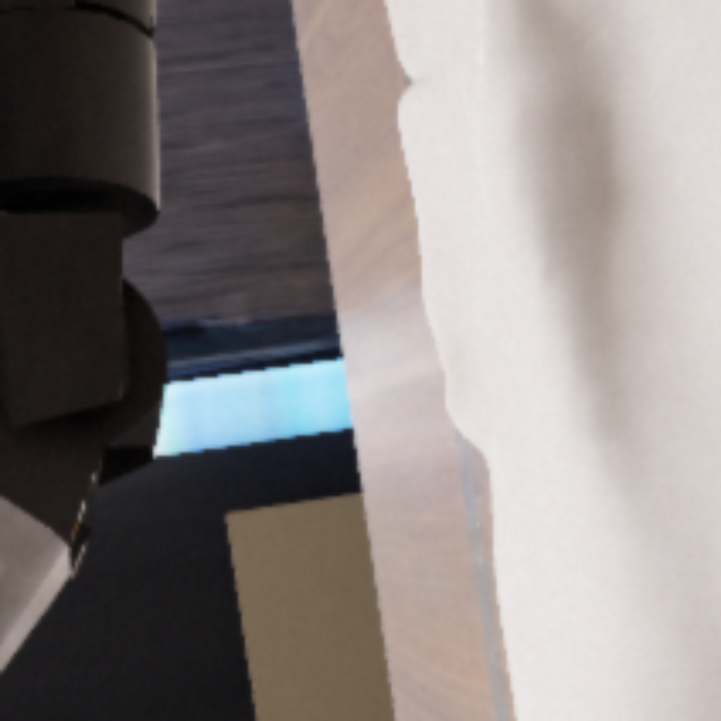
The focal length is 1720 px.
Please tell me the depth of the surface at 450,290 as seen from the camera.
Answer: approx. 63.2 cm
Find the distance between the surface at 314,287 and the camera.
Answer: approx. 210.9 cm
the surface at 647,1 or the surface at 300,698 nearer to camera
Answer: the surface at 647,1
Guess how far the surface at 695,134 is from the lens.
Answer: approx. 40.0 cm
